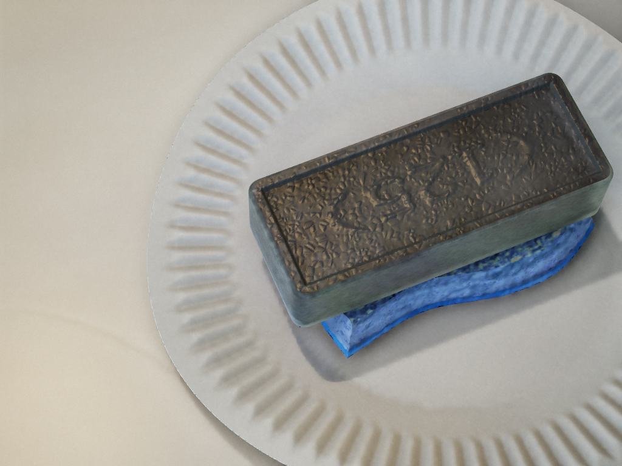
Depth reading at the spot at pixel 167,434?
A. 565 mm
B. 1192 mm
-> A
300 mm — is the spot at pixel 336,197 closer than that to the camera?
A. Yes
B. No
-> B
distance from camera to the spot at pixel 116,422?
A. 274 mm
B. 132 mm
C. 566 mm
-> C
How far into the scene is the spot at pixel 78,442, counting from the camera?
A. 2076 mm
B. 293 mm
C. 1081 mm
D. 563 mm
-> D
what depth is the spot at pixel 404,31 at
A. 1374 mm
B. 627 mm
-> B
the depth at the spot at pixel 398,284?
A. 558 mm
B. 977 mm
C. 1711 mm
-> A
